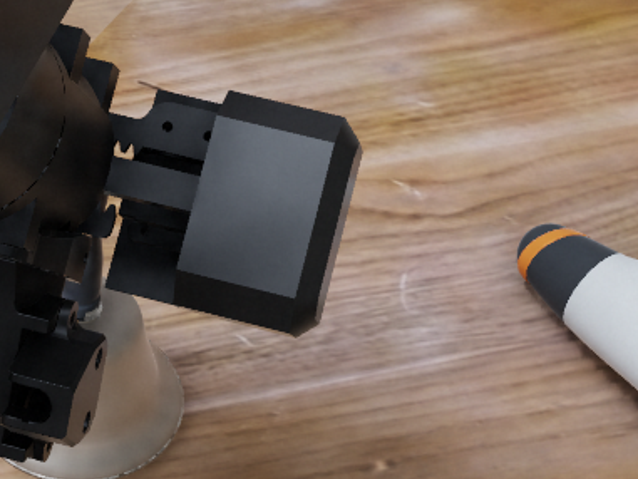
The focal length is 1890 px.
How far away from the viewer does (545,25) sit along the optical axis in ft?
2.851

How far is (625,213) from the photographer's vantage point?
0.789 m

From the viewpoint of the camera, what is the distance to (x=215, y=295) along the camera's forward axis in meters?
0.512

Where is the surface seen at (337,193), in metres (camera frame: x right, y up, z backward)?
(0.005, 0.013, -0.512)

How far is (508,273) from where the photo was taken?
2.482ft

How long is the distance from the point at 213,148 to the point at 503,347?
247 millimetres

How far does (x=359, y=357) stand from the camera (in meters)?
0.717

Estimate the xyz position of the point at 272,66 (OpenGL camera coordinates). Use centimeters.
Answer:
(-2.1, 7.6, -82.7)

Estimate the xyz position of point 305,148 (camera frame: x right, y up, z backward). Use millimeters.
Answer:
(-4, 25, -511)

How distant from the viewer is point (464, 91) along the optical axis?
830 mm

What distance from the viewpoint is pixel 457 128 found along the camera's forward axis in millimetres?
813

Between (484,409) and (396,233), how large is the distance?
0.093m

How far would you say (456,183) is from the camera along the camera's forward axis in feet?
2.589

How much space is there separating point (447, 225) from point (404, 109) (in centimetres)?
7.0

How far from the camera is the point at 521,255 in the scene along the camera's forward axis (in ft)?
2.429

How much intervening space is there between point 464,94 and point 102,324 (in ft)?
0.810
